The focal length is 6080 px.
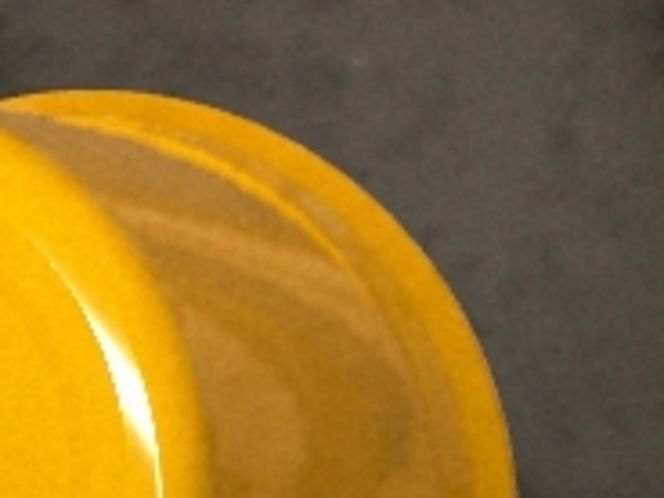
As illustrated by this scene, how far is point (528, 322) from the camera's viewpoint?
60.5 centimetres

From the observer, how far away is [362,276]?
1.685 feet

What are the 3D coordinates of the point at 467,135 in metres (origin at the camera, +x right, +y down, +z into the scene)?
(0.014, -0.012, 0.617)

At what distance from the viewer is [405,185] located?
613mm

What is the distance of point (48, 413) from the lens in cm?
45.5

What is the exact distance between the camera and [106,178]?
468 millimetres

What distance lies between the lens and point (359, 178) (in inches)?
24.12

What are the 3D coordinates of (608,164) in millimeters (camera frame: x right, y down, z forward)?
(28, -9, 617)

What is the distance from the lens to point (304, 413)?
0.479 m

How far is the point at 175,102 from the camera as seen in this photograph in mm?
528

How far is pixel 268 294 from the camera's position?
483 mm

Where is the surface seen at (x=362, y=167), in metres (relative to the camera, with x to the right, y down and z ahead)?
(0.003, -0.008, 0.614)
